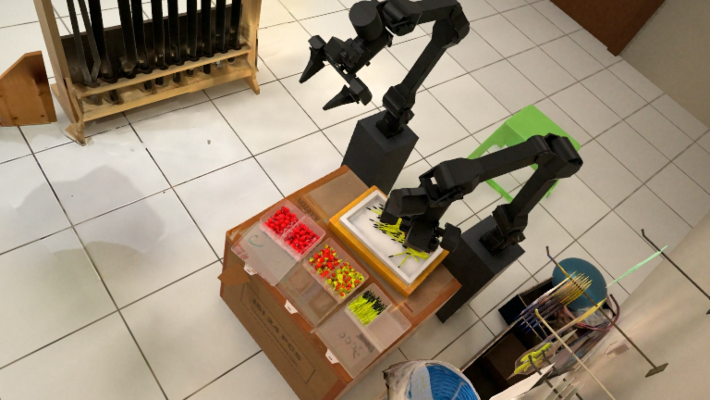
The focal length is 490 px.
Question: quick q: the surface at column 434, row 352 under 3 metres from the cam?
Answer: yep

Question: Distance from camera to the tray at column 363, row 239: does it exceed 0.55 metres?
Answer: yep

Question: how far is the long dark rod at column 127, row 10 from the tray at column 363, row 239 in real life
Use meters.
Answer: Around 0.91 metres.

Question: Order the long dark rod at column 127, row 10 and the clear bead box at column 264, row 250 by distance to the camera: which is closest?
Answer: The nearer one is the clear bead box.

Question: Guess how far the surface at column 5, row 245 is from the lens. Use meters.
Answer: The depth is 1.33 metres.

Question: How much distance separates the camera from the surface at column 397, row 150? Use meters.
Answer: Maybe 1.47 metres.

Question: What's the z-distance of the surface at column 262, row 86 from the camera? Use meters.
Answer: It's roughly 1.95 metres from the lens.

